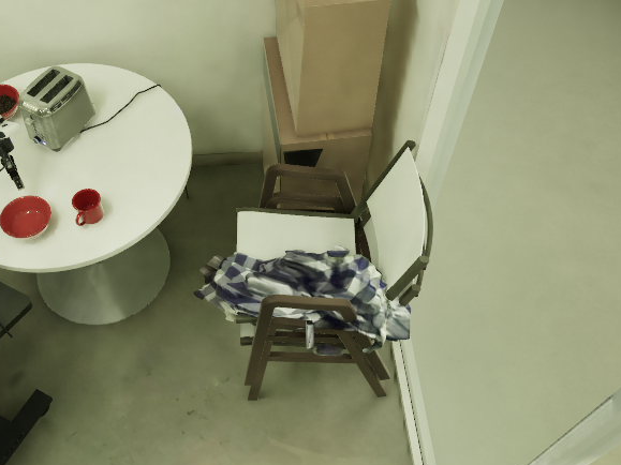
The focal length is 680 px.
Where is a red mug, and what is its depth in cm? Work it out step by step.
Location: (91, 197)
Endpoints: (84, 188), (91, 224)
Size in the image = √((91 - 84)² + (224 - 188)²) = 37 px
Actual size ≈ 11.8 cm
Depth = focal length × actual size / size in the image = 680 × 11.8 / 37 = 216.9 cm
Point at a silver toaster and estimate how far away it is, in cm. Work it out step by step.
Location: (58, 101)
Endpoints: (28, 134), (83, 79)
Size in the image = √((83 - 28)² + (134 - 79)²) = 78 px
Actual size ≈ 27.3 cm
Depth = focal length × actual size / size in the image = 680 × 27.3 / 78 = 238.0 cm
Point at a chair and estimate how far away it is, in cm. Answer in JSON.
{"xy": [276, 234], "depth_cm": 236.2}
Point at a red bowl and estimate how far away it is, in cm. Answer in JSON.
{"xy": [14, 216], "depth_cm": 220.8}
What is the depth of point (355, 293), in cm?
211.6
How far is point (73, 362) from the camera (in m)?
2.76
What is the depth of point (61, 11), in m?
2.48
